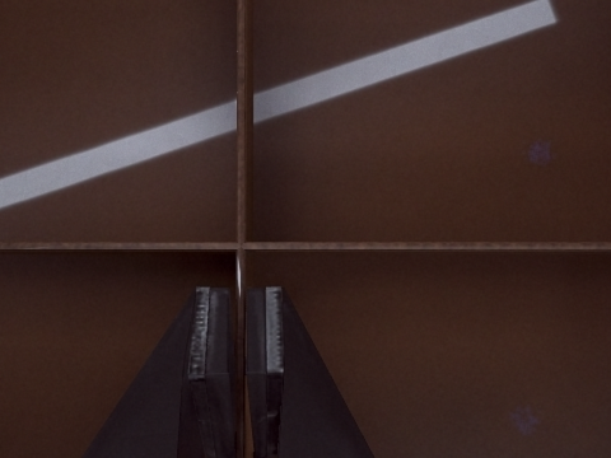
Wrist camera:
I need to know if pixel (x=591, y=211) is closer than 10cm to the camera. nope
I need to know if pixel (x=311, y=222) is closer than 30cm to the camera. yep
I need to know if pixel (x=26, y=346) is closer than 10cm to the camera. nope
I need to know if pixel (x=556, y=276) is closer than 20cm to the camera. yep
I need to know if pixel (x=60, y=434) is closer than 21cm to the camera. yep
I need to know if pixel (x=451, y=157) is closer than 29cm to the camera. yep
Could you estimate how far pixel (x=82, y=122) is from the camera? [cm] about 14.4cm
